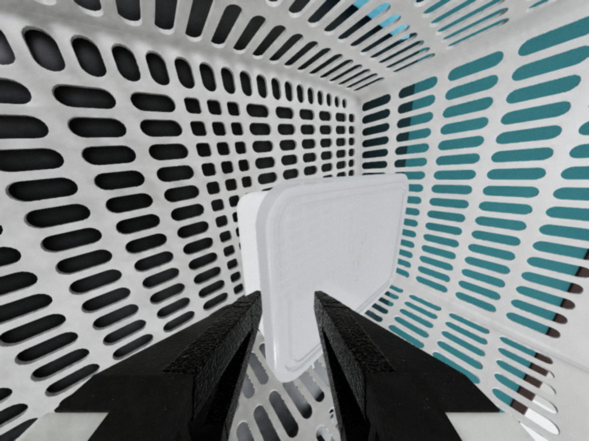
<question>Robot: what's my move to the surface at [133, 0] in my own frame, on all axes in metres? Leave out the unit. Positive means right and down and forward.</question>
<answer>[-0.083, -0.170, 0.031]</answer>
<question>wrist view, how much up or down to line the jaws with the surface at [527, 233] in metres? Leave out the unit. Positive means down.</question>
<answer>-0.023</answer>
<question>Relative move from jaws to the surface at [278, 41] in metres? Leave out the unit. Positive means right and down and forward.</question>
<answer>[-0.007, -0.164, 0.054]</answer>
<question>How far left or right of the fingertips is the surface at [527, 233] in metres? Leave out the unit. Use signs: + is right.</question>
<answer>0.223</answer>
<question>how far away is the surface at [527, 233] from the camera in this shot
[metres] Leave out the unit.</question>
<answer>0.170</answer>
